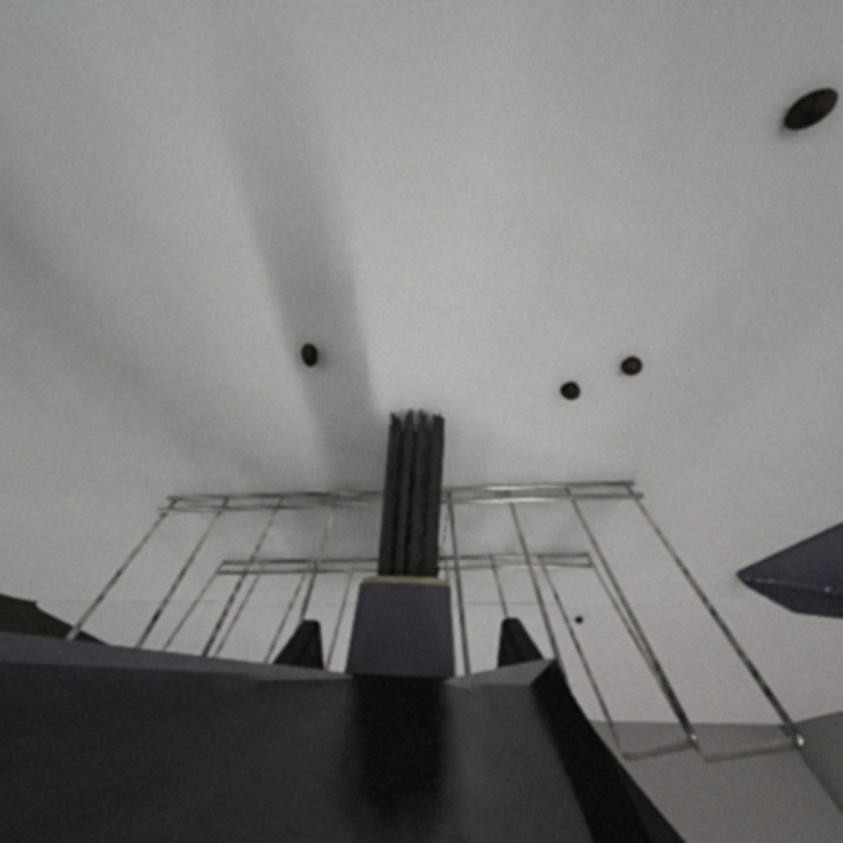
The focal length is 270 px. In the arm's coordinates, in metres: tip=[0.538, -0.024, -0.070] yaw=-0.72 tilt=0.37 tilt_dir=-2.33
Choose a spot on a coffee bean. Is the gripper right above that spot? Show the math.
Coffee bean: pixel (796, 119)
Spot straight below the gripper: (412, 617)
Gap right in the image ≈ 0.110 m
Gap up in the image ≈ 0.137 m
Image right, in the arm's axes = (cos(yaw), sin(yaw)) = (cos(-0.72), sin(-0.72)) = (0.752, -0.659)
Image up, in the arm's axes = (-sin(yaw), cos(yaw)) = (0.659, 0.752)
Move = gap right * image right + gap up * image up = 0.110 * (0.752, -0.659) + 0.137 * (0.659, 0.752) = (0.173, 0.031) m
Target = tip + move = (0.538, -0.024) + (0.173, 0.031) = (0.711, 0.007) m
Distance to move = sqrt(0.173^2 + 0.031^2) = 0.176 m
Lined up (within 0.02 m)? 0.176 >= 0.02, so no
